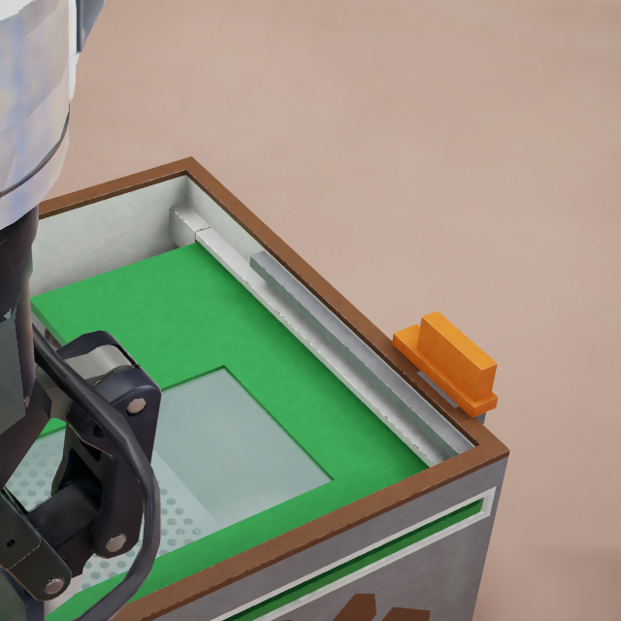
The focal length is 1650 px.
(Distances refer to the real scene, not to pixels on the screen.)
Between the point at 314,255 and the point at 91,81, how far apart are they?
0.21m

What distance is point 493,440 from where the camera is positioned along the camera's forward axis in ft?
2.00

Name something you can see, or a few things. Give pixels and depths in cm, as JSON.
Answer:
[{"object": "grey open-top box", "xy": [414, 383], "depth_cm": 63.3}]

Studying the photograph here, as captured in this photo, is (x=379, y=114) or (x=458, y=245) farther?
(x=379, y=114)

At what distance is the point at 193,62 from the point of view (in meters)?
1.05

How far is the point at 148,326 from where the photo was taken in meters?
0.68

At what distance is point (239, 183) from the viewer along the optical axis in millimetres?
945

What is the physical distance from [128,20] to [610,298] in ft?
1.26

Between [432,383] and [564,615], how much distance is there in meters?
0.14

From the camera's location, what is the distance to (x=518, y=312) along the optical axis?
2.866 ft

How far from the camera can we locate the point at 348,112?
1016 mm

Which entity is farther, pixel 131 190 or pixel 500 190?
pixel 500 190

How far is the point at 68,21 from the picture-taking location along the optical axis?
1.062ft

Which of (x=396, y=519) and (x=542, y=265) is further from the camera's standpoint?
(x=542, y=265)

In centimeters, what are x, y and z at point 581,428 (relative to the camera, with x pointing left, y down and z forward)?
(-13.2, 5.7, 80.6)

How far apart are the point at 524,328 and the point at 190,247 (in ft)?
0.71

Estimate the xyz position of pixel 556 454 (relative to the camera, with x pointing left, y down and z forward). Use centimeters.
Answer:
(-11.7, 6.9, 79.0)

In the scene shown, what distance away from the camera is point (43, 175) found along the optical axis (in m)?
0.33
